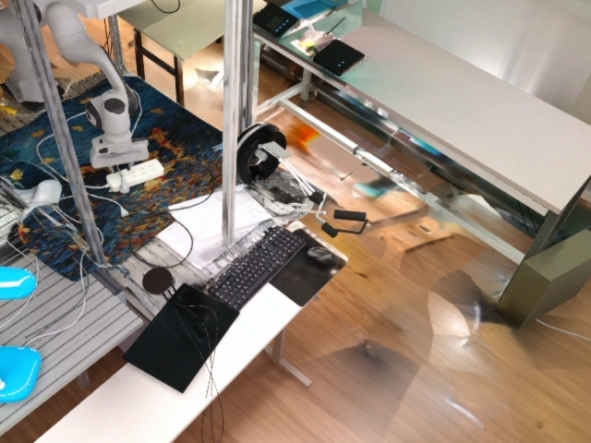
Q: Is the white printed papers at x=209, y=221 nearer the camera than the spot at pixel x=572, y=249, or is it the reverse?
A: white printed papers at x=209, y=221
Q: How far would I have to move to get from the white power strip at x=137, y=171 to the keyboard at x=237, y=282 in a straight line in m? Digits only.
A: 0.63
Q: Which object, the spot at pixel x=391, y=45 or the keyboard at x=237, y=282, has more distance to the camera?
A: spot at pixel x=391, y=45
